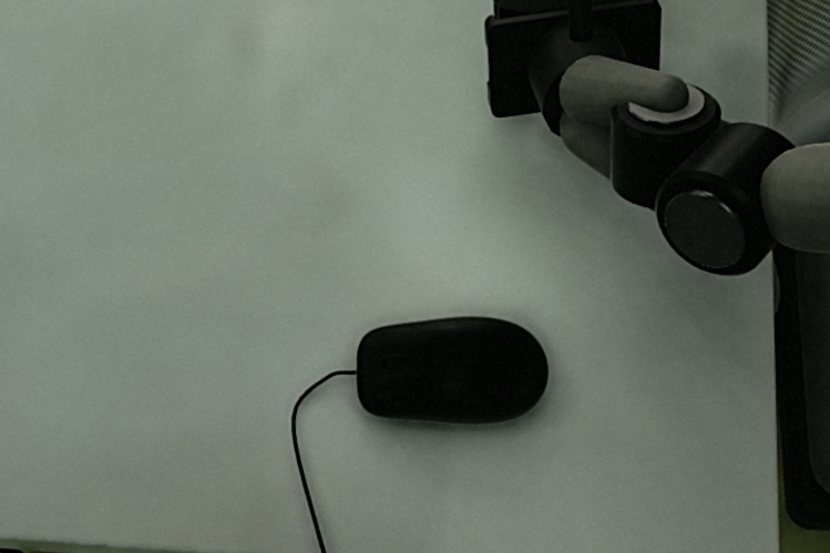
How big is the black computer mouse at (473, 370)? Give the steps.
Actual size ≈ 11.1 cm
Endpoints: (357, 370), (548, 370)
Size in the image = 548 - 357 = 191 px
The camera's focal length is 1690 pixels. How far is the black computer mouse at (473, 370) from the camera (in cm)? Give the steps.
Depth = focal length × actual size / size in the image = 1690 × 11.1 / 191 = 98.2 cm
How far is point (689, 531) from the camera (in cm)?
95.6
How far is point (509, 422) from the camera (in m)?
0.987
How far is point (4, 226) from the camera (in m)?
1.056
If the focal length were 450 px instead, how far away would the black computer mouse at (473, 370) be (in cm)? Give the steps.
Depth = focal length × actual size / size in the image = 450 × 11.1 / 191 = 26.2 cm
